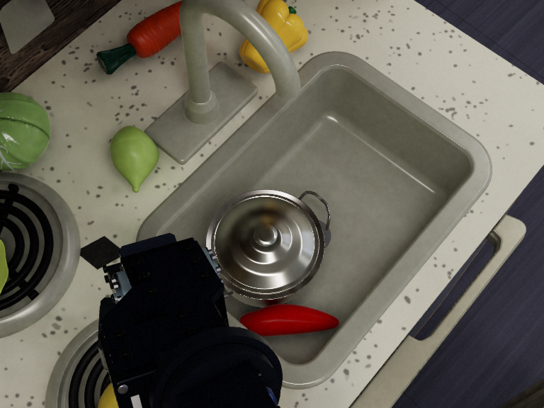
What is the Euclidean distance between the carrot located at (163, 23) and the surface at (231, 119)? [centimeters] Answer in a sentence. The distance is about 10.3cm.
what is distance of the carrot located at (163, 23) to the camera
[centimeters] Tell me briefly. Maybe 66.0cm.
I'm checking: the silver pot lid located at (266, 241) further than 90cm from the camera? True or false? False
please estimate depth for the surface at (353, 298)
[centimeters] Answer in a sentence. It's roughly 65.6cm from the lens.
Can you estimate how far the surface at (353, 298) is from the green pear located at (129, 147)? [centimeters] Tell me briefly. Best guess: 22.8cm.
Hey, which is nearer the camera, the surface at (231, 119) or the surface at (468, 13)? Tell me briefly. Looks like the surface at (231, 119).
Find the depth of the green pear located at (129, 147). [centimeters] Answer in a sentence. Its depth is about 61.6cm.
